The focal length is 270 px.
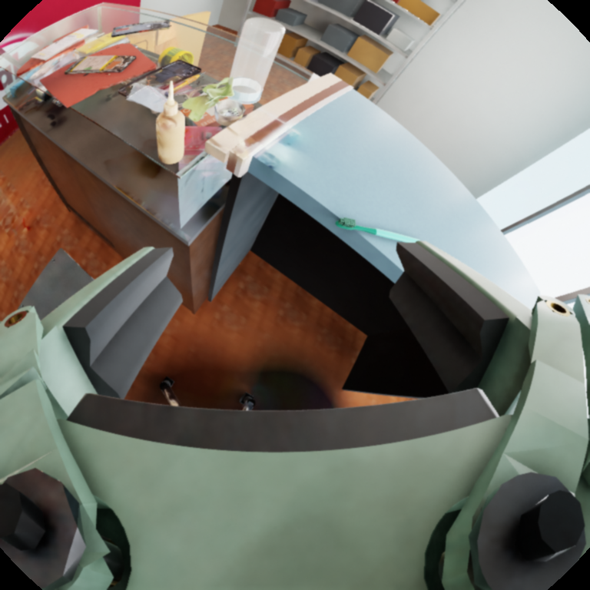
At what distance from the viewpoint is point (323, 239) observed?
1037mm

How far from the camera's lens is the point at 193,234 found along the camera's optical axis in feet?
1.57

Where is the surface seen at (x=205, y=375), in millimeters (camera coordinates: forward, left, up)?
(1201, 431, -387)

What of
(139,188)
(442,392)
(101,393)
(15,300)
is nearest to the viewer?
(101,393)

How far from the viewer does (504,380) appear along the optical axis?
0.04 metres

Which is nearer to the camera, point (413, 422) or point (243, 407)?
point (413, 422)

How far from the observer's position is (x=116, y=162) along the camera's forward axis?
0.45 m

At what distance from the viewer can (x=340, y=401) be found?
55.32 inches

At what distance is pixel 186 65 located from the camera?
37.6cm

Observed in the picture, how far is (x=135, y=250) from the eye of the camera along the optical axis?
34.04 inches

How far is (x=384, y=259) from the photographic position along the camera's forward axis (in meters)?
0.39

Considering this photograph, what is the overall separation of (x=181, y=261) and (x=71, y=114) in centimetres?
55.8

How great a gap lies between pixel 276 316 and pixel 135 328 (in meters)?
1.34

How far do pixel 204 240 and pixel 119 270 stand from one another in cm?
55.9

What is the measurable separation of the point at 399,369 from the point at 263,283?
808 millimetres

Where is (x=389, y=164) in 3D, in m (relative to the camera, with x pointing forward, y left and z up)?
(0.456, -0.184, 0.253)

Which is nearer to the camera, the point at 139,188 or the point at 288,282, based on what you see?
the point at 139,188
